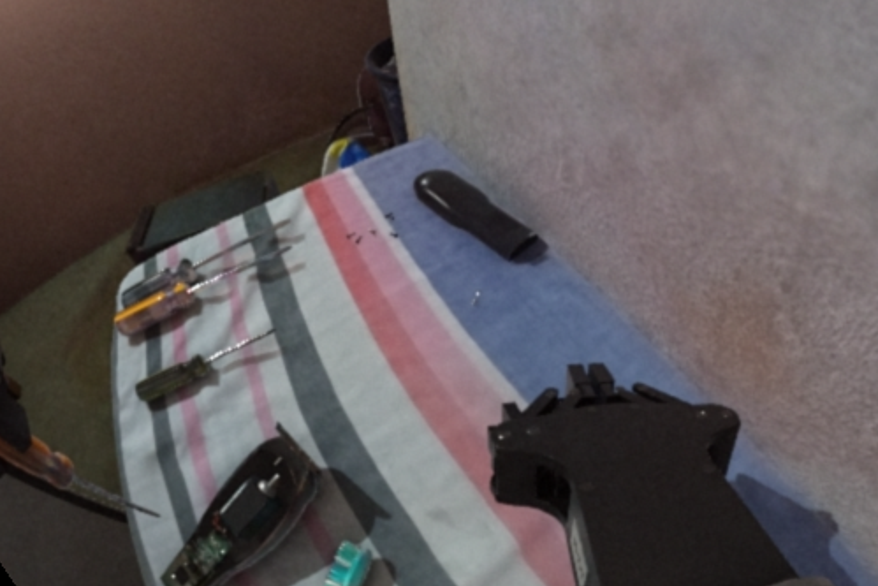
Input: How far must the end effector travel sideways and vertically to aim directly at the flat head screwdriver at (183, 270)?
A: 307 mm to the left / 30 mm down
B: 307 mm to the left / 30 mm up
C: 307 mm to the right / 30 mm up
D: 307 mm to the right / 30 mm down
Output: B
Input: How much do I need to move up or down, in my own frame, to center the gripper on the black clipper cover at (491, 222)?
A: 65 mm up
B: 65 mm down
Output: A
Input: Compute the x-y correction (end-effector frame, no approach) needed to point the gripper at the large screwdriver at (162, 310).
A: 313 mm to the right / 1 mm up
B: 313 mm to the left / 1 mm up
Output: B
